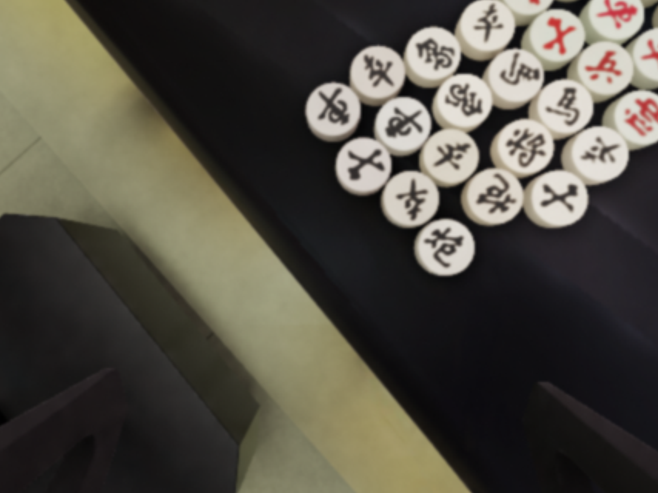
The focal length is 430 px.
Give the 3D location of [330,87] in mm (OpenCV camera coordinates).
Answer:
(0, -77, 206)

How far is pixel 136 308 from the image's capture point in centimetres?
71.8

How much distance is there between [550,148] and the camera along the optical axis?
205 millimetres

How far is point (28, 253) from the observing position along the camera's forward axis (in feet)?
2.30

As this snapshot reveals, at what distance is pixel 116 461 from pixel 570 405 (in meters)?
0.77

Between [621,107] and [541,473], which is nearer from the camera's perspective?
[541,473]

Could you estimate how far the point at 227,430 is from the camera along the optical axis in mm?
686

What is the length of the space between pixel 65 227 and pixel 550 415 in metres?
0.79

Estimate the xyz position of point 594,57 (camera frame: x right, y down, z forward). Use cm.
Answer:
(12.5, -9.0, 20.7)

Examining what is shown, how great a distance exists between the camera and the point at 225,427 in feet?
2.26

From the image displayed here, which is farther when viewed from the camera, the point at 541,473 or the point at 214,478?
the point at 214,478

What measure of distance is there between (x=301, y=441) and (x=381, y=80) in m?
0.88

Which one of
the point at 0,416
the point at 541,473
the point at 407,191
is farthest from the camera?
the point at 0,416

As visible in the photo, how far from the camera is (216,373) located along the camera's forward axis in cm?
81.4

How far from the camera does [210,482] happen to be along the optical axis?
0.68 meters

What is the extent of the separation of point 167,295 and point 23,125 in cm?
53.3

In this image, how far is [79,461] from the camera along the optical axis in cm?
9.2
